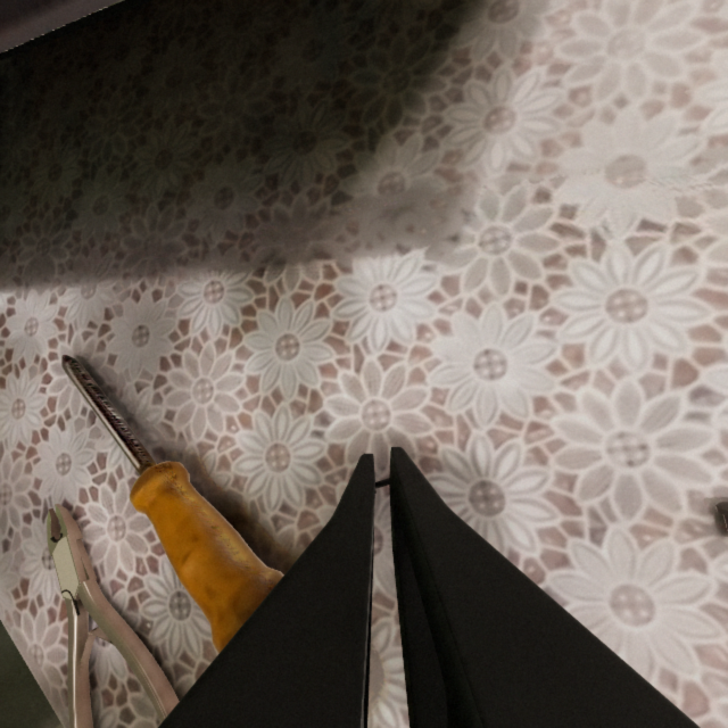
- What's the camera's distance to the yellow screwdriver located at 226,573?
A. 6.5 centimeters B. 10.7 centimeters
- B
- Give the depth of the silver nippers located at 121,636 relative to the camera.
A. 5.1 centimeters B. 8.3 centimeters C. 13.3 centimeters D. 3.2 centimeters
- C
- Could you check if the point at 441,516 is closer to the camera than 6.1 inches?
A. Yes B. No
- A
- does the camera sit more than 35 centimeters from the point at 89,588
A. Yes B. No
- B
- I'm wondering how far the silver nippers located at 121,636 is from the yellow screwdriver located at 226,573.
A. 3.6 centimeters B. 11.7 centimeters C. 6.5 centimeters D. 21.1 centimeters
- C
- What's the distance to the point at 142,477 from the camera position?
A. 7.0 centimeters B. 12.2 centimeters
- B
